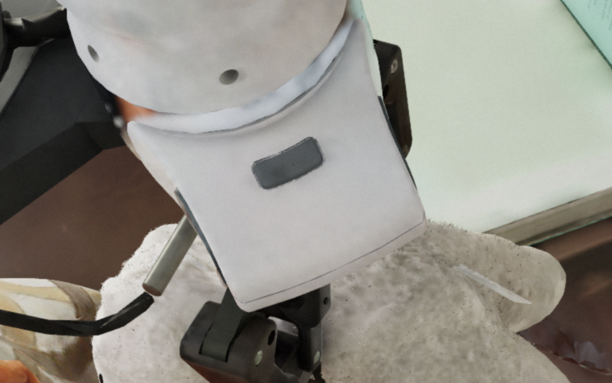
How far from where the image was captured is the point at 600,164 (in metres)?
1.229

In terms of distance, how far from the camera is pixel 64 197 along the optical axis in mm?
1513

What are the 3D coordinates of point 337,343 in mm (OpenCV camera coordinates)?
(11, 56, 821)

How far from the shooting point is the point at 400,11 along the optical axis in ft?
4.302

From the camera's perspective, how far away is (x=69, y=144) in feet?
2.387

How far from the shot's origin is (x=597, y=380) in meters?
1.159

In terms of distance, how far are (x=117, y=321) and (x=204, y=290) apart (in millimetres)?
154

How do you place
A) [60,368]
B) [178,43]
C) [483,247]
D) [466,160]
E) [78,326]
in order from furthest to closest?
[60,368] > [466,160] > [483,247] > [78,326] > [178,43]

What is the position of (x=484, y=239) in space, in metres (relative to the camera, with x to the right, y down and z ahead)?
(0.069, 0.019, 0.859)

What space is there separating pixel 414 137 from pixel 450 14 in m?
0.102

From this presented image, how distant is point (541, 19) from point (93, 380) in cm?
34.7

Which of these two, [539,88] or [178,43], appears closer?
[178,43]

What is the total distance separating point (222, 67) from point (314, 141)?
3.9 cm

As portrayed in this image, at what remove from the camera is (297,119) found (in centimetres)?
66.8

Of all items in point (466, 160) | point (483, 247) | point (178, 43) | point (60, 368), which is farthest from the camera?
point (60, 368)

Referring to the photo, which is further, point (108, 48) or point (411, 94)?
point (411, 94)

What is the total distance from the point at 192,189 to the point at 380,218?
57mm

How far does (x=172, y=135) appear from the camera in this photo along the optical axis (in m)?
0.671

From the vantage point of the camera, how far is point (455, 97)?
4.150 ft

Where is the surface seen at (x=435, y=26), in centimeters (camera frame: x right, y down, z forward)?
(7.6, -9.7, 130.3)

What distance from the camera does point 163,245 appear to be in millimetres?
872

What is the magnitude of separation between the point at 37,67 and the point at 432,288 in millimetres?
175

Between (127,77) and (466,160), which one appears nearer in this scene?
(127,77)
